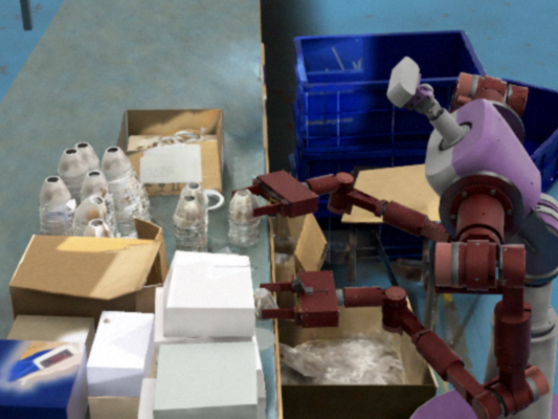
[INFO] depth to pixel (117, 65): 395 cm
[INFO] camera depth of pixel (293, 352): 351 cm
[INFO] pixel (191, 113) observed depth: 332 cm
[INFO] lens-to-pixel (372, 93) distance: 391 cm
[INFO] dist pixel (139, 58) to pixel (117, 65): 9 cm
